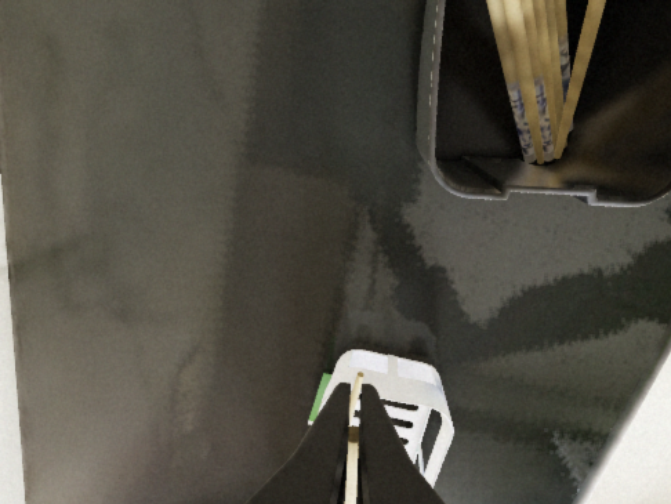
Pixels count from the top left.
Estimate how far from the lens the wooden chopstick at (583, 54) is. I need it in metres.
0.212 metres.
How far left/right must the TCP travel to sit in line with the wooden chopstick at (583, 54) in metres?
0.113 metres to the right.
